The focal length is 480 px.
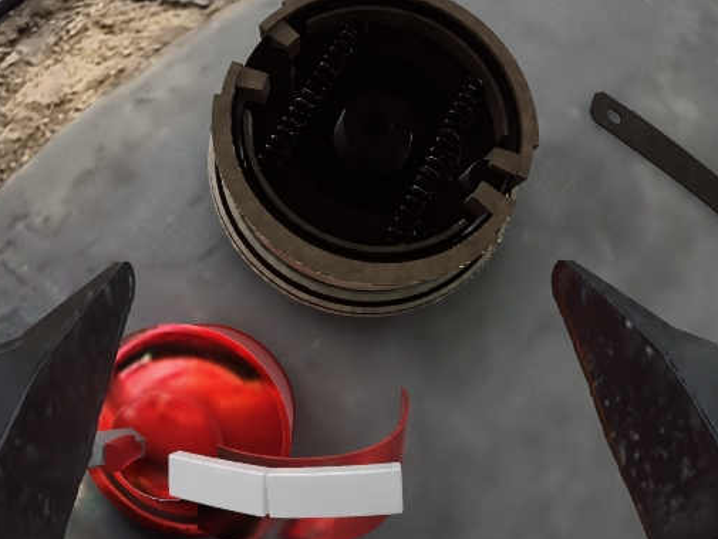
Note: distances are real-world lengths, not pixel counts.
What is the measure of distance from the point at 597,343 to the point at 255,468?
0.318 ft

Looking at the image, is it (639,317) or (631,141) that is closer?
(639,317)

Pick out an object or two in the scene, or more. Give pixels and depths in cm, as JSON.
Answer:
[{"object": "round grey brown housing", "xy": [407, 94], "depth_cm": 22.1}]

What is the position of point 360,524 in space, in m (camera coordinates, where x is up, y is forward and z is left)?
(-0.090, 0.156, -0.002)

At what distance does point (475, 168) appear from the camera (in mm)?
179

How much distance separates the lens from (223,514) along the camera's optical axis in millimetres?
145

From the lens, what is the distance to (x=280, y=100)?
0.602ft

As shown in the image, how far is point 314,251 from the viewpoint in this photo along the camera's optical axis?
16.4 cm

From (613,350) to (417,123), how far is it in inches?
6.22

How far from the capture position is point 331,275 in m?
0.164

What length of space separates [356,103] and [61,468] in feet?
0.542

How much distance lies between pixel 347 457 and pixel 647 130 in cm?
25.8

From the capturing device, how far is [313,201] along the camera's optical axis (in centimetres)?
18.1

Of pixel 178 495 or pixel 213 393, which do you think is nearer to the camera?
pixel 178 495

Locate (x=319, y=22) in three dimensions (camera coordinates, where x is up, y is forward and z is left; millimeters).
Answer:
(102, 180, 15)

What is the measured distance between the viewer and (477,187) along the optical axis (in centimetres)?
17.8

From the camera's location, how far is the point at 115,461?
124 mm

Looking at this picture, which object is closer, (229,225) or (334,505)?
(334,505)
